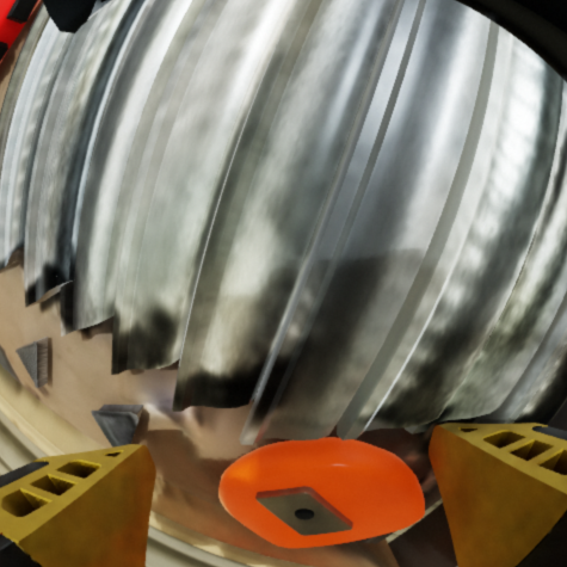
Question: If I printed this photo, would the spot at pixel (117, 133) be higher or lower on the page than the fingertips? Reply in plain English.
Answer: The spot at pixel (117, 133) is higher in the photo.

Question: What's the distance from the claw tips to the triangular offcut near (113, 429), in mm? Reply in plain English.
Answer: The triangular offcut near (113, 429) lies roughly 84 millimetres from the fingertips.

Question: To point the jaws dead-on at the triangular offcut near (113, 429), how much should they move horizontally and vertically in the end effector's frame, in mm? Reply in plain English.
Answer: In gripper coordinates, pointing the fingers straight at the triangular offcut near (113, 429) calls for a shift of 79 millimetres to the left and 15 millimetres down.

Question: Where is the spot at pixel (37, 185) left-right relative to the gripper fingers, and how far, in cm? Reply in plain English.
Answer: The side offset from the fingertips to the spot at pixel (37, 185) works out to 8.6 centimetres to the left.

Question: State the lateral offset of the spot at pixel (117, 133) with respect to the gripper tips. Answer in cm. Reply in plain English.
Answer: The lateral offset of the spot at pixel (117, 133) from the gripper fingertips is 4.9 centimetres to the left.

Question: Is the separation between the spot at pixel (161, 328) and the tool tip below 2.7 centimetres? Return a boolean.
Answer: False

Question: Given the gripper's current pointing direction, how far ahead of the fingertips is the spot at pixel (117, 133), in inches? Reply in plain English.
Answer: The spot at pixel (117, 133) lies ahead of the gripper tips, along the gripper axis, by 0.2 inches.

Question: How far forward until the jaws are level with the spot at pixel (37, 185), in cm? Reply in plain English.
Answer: In the gripper's forward direction, the gap from the tips to the spot at pixel (37, 185) measures 1.1 centimetres.

